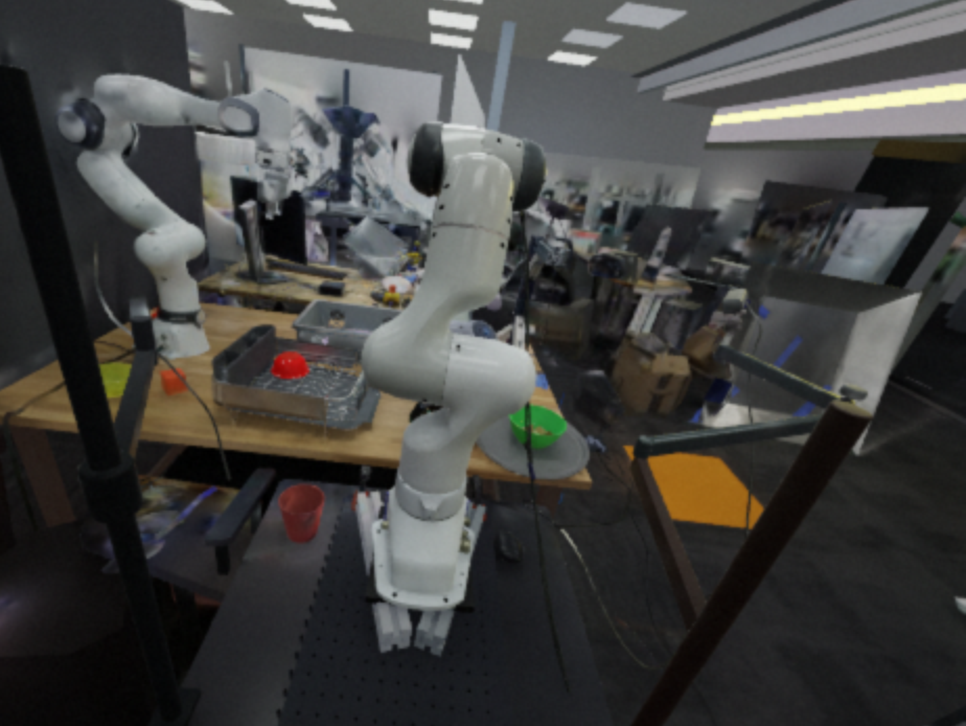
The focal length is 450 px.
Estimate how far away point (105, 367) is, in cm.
123.5
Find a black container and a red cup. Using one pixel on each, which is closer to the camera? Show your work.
Black container: pixel (235, 373), depth ≈ 113.7 cm
Red cup: pixel (300, 528), depth ≈ 81.6 cm
Compare the depths: 81.6 < 113.7
Closer to the camera: red cup
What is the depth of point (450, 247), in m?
0.595
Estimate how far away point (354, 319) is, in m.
1.757
